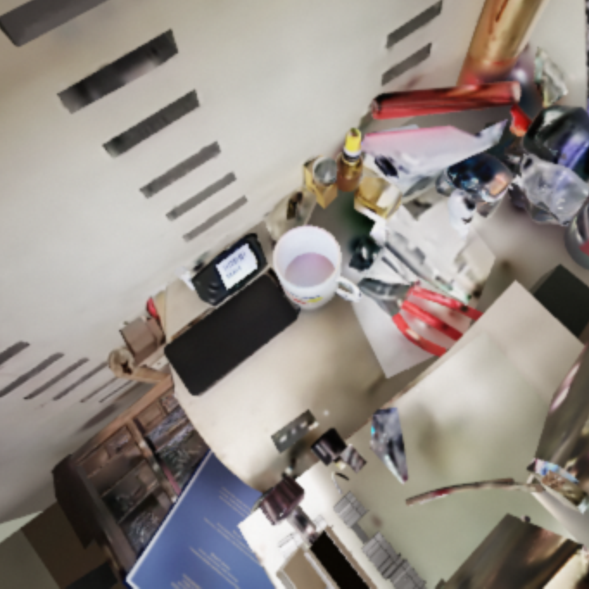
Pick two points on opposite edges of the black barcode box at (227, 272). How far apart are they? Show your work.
Real span ≈ 10.4 cm
Opposite edges: (192, 290), (264, 255)
Span in the image = √((264 - 192)² + (290 - 255)²) = 80 px
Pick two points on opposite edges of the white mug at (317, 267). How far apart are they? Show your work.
Real span ≈ 7.8 cm
Opposite edges: (281, 285), (340, 257)
Span in the image = √((340 - 281)² + (285 - 257)²) = 65 px
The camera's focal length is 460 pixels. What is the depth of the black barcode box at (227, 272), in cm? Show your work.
Distance from the camera = focal length · real span / span in the image = 460 · 10.4 / 80 = 59.8 cm
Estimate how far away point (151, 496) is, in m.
0.772
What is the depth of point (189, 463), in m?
0.776
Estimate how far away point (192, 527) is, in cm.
73.0
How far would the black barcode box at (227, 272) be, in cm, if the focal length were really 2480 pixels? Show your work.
Distance from the camera = focal length · real span / span in the image = 2480 · 10.4 / 80 = 322.4 cm
